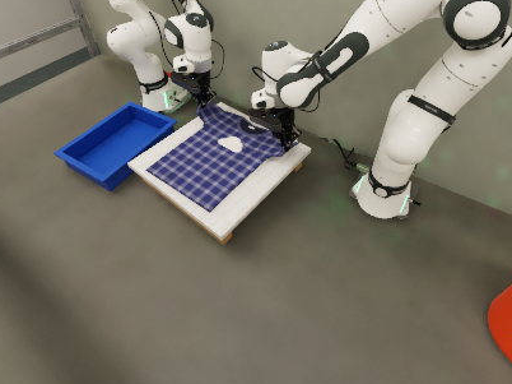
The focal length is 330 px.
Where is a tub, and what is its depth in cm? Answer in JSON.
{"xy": [92, 156], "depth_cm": 130.6}
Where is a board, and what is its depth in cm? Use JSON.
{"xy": [220, 221], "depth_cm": 96.6}
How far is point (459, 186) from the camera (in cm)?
112.8
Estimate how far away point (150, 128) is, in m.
1.425
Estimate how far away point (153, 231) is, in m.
1.054
